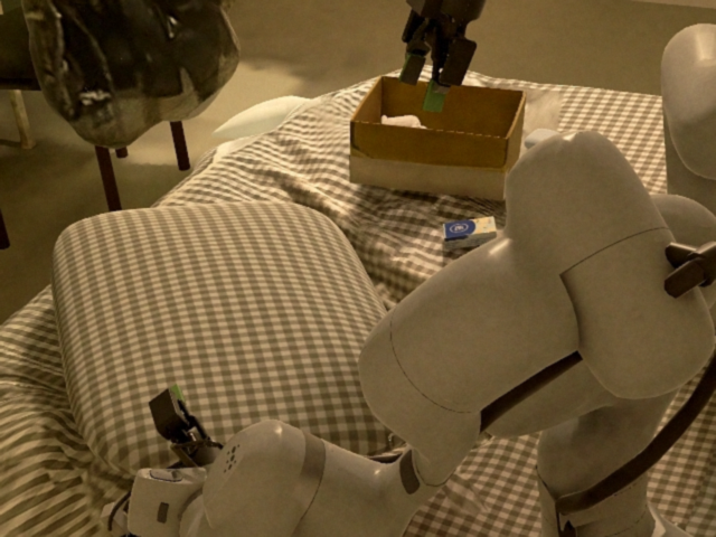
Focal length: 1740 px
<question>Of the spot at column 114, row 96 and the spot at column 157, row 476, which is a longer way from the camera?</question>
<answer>The spot at column 114, row 96</answer>
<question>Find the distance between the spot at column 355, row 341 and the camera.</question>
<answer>About 208 cm</answer>
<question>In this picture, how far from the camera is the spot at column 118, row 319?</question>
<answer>About 212 cm</answer>
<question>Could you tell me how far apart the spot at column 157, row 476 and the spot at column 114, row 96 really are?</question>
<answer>About 191 cm</answer>
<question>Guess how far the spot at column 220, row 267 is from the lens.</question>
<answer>About 220 cm</answer>
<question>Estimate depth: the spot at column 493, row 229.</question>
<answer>About 235 cm</answer>
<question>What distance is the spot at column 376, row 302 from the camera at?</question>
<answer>About 222 cm</answer>
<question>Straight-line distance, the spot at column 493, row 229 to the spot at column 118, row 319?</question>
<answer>About 54 cm</answer>
